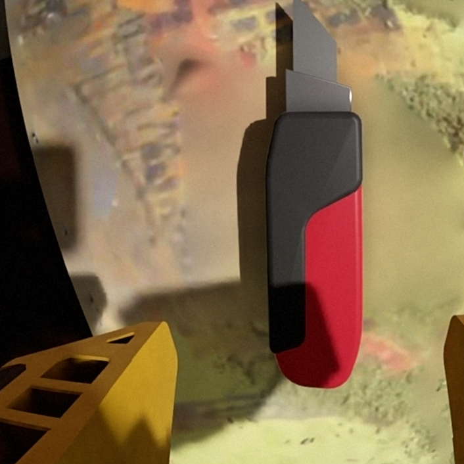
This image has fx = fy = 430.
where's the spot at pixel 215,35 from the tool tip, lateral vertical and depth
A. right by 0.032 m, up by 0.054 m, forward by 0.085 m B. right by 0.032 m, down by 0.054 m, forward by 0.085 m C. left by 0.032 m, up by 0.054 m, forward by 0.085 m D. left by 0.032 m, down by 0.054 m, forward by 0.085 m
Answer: C.
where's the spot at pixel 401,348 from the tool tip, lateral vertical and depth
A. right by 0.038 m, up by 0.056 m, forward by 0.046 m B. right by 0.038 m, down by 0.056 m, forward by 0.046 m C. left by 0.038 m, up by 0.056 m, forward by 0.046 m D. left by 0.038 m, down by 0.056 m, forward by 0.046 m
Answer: B.
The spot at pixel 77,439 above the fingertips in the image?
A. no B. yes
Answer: A.
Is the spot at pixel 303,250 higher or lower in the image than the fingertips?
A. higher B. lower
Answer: A.
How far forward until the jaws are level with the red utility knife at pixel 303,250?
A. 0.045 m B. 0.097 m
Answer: A.
